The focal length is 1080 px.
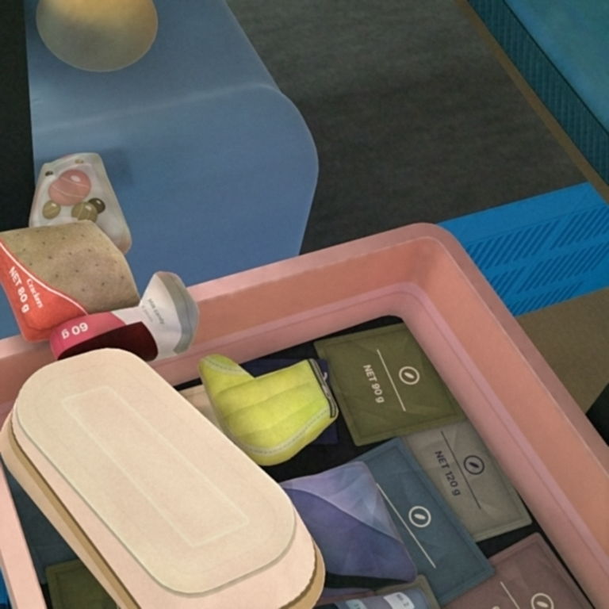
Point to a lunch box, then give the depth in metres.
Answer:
(143, 510), 0.451 metres

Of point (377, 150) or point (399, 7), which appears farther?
point (399, 7)

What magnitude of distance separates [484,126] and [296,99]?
0.23 m

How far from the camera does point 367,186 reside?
1247 mm

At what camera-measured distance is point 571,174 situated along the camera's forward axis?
1.31m

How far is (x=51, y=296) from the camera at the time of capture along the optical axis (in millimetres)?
496

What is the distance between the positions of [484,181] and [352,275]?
0.71 m

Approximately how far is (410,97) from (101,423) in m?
0.95

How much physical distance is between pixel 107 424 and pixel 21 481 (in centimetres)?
4.9

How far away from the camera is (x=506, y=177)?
129.2 centimetres

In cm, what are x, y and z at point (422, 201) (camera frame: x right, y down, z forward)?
(13.6, -11.9, 124.7)

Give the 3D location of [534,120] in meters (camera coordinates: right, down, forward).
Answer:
(0.289, -0.231, 1.358)

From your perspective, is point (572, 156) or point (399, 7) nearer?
point (572, 156)

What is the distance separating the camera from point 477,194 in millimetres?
1268

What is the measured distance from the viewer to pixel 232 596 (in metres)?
0.44

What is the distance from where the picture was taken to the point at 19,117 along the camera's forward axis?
1.857 ft

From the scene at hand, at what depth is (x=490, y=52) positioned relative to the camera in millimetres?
1421

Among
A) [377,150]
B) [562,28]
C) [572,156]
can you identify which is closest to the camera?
[562,28]
